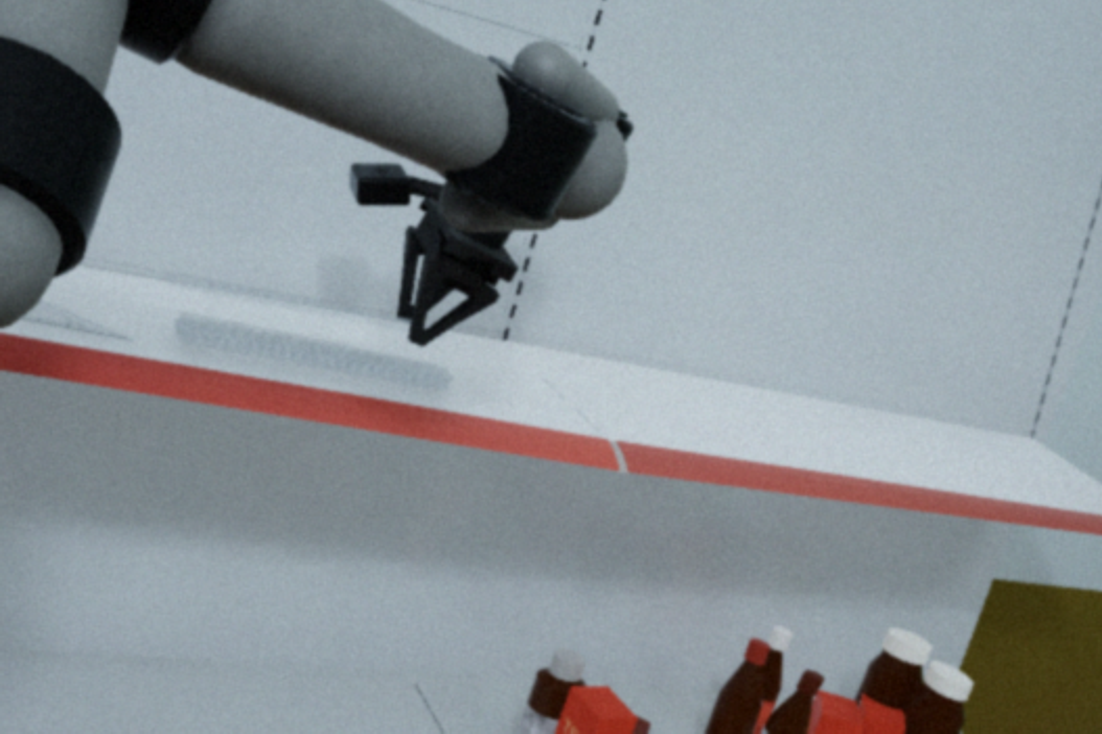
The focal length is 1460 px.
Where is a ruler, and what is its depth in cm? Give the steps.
Position in the image: (421, 369)
Edge pixels: (182, 318), (451, 374)
Apparent size = sqrt((451 - 182)^2 + (374 - 318)^2) = 275 px
Actual size: about 22.3 cm
Distance from the camera = focal length * actual size / apparent size = 1460 * 22.3 / 275 = 118.4 cm
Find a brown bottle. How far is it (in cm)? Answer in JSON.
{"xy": [739, 709], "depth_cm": 151.3}
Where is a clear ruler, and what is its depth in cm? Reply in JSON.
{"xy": [348, 312], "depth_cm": 119.9}
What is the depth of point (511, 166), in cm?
79.4
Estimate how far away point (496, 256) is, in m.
1.176
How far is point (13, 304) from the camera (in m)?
0.574
